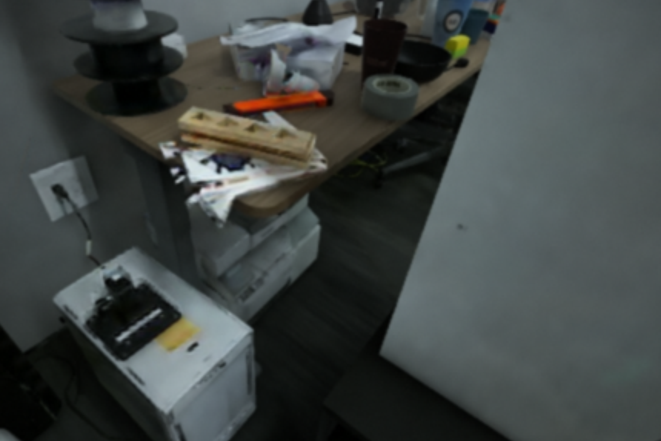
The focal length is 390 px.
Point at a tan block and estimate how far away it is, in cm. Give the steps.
Position in the image: (237, 142)
Opposite edges: (178, 119), (313, 153)
Size in the image = √((313 − 178)² + (153 − 119)²) = 139 px
Actual size ≈ 23.0 cm
Depth = focal length × actual size ÷ size in the image = 390 × 23.0 ÷ 139 = 64.5 cm
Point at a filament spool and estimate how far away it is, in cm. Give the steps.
Position in the image: (151, 57)
Opposite edges: (77, 57), (180, 52)
Size in the image = √((180 − 77)² + (57 − 52)²) = 103 px
Actual size ≈ 19.4 cm
Depth = focal length × actual size ÷ size in the image = 390 × 19.4 ÷ 103 = 73.5 cm
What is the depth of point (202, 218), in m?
1.160
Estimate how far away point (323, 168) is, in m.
0.621
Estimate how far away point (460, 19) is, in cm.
102.2
